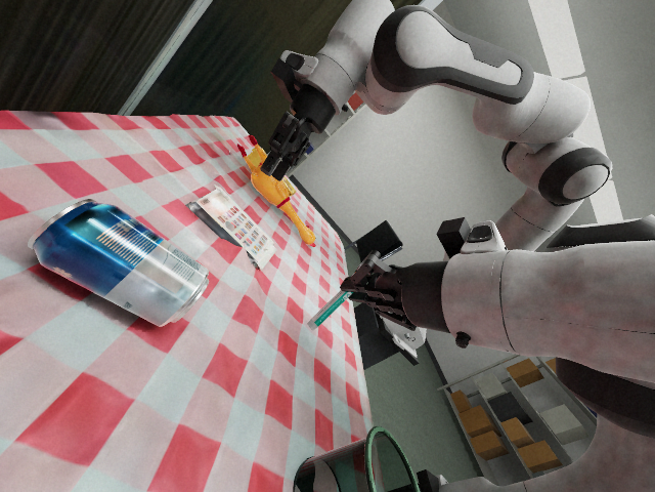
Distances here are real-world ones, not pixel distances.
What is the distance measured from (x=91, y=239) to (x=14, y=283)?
6.0 cm

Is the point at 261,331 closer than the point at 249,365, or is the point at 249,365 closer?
the point at 249,365

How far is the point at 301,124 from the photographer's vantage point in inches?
16.00

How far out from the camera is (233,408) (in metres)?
0.231

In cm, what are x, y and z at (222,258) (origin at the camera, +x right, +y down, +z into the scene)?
(-15.8, 1.9, 35.4)

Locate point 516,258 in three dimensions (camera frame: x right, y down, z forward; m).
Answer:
(0.150, 0.010, 0.186)

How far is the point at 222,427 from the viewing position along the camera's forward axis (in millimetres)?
210

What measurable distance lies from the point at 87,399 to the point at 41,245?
111 mm

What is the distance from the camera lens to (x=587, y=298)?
0.142 m

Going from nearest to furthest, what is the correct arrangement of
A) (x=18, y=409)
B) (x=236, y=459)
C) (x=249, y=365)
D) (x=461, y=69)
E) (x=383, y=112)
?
(x=18, y=409)
(x=236, y=459)
(x=249, y=365)
(x=461, y=69)
(x=383, y=112)

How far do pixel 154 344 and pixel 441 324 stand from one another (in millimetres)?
267

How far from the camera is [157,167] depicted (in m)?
0.359

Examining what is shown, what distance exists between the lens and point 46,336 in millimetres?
161

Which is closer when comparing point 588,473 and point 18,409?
point 18,409

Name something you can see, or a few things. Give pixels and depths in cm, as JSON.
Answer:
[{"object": "orange rubber chicken", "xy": [282, 203], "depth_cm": 61.2}, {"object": "green marker", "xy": [341, 295], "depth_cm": 36.4}, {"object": "white card box", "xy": [213, 205], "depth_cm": 39.4}]

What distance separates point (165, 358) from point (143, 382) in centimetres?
2.4

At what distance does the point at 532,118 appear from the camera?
1.348ft

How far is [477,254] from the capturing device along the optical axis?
0.216 m
